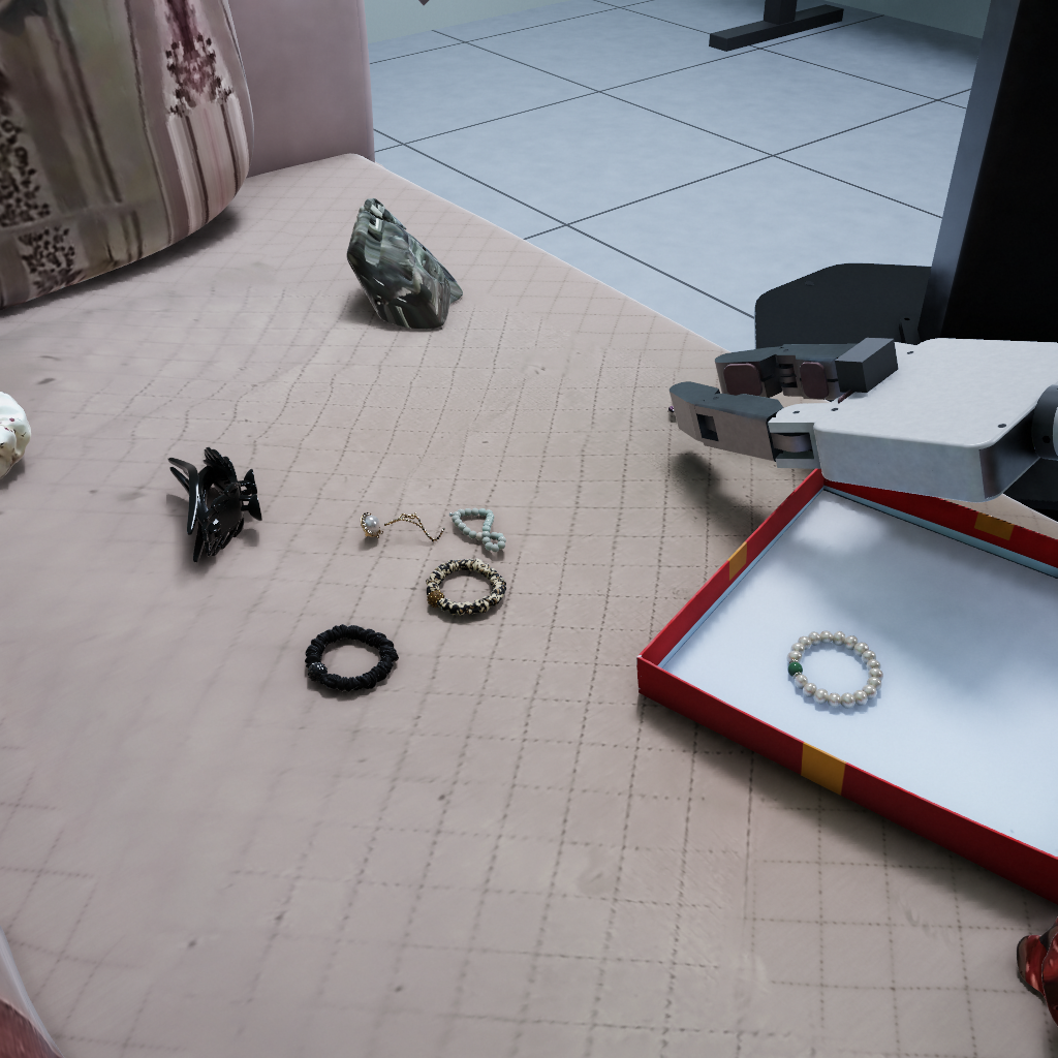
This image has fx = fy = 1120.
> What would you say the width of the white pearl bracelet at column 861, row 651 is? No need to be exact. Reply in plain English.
It measures about 2 inches.
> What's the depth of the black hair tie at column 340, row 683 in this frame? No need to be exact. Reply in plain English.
Somewhere near 28 inches.
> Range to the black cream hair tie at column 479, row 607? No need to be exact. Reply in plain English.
Roughly 30 inches from the viewpoint.
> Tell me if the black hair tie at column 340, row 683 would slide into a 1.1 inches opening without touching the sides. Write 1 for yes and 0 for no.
0
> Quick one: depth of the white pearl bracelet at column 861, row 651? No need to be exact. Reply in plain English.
That's 28 inches.
